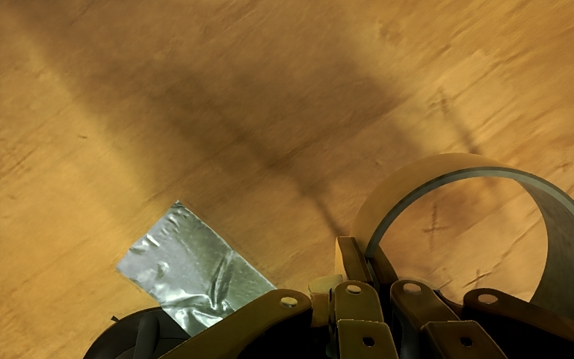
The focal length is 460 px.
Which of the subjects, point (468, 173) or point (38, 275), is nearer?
point (468, 173)

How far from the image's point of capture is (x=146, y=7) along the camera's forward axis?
0.209 metres

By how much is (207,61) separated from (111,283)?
0.123 metres

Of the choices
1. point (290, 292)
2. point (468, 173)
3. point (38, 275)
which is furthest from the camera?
point (38, 275)

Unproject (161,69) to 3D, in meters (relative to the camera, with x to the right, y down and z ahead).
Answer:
(-0.059, -0.052, 0.215)

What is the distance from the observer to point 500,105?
0.228m

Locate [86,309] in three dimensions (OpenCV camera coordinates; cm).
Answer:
(-10.4, 6.7, 23.7)

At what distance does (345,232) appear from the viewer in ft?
0.777

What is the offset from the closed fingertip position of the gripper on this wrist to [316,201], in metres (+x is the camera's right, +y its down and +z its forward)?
(-0.010, -0.020, 0.061)

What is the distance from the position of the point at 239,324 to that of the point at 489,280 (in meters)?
0.185

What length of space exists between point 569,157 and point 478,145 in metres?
0.049

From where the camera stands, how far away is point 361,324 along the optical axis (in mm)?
101

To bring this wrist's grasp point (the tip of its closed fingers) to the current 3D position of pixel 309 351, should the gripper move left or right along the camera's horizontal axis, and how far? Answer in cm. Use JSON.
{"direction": "left", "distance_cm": 1.9}

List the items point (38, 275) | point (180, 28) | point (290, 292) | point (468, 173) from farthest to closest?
point (38, 275)
point (180, 28)
point (468, 173)
point (290, 292)

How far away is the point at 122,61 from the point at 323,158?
0.107m

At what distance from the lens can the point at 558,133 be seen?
0.763 feet

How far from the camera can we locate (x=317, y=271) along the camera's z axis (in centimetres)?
24.0

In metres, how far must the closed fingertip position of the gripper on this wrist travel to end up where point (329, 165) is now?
0.069

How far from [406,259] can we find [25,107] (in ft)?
0.668

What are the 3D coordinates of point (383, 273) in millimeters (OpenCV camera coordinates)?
(30, 29, 141)

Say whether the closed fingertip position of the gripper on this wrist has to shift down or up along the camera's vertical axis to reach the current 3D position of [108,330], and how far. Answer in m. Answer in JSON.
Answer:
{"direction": "down", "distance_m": 0.047}

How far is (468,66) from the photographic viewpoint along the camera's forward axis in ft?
0.732

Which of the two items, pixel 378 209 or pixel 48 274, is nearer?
pixel 378 209

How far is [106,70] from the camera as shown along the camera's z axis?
21.4cm

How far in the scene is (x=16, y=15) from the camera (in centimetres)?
20.7

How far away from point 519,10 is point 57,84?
0.728 ft

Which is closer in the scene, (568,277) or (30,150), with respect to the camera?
(568,277)
